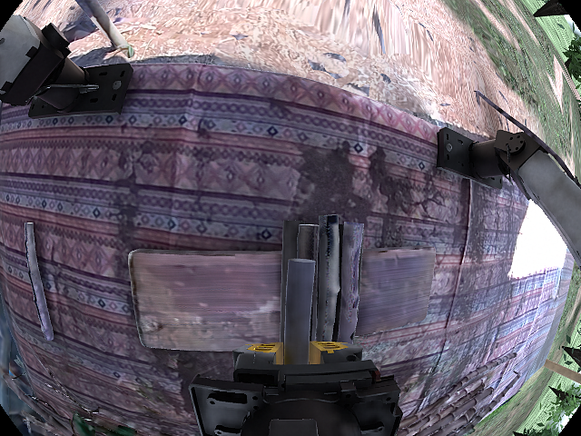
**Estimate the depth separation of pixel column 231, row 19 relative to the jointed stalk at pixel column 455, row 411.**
about 24.2 in

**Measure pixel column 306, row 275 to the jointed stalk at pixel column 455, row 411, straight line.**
about 25.0 in

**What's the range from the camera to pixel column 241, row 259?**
about 10.0 in

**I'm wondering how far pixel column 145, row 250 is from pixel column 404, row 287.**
about 13.4 in

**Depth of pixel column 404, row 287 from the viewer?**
about 11.7 in

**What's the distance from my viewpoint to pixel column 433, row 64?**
about 48.8 in

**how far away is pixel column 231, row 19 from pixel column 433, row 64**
about 54.2 in

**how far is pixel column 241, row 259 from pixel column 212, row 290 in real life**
about 1.9 in

